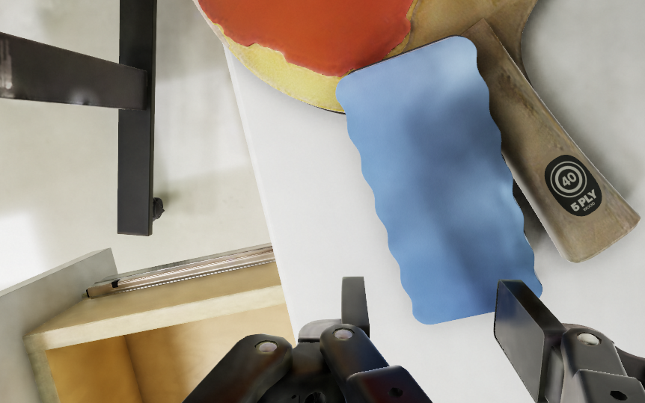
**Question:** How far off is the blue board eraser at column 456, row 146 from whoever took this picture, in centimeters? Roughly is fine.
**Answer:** approx. 17 cm

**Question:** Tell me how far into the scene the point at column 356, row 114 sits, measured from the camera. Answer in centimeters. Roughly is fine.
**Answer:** approx. 17 cm

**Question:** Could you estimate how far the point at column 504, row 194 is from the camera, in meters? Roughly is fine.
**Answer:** approx. 0.17 m

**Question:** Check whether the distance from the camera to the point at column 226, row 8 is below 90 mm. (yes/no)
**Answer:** no

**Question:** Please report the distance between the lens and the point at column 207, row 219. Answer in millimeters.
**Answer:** approx. 1120 mm

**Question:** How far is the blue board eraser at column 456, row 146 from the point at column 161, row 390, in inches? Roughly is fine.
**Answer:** approx. 14 in

